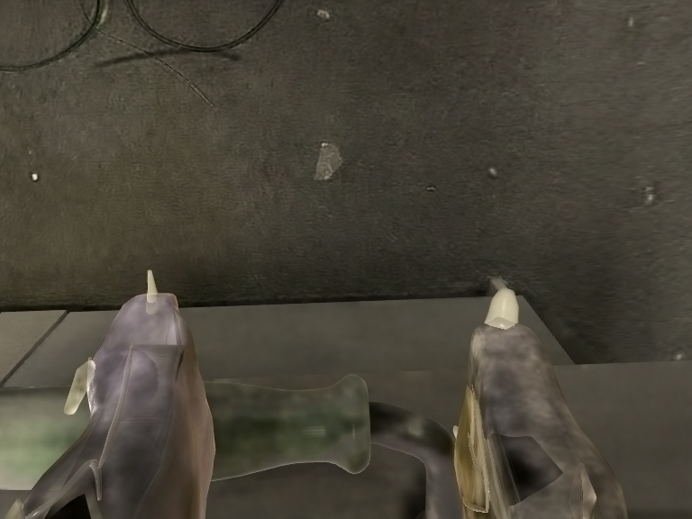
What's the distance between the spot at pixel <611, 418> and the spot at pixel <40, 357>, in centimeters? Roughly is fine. 71 centimeters
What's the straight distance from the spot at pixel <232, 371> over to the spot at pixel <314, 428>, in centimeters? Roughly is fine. 60 centimeters
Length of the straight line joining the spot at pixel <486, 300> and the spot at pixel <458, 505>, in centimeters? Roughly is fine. 75 centimeters
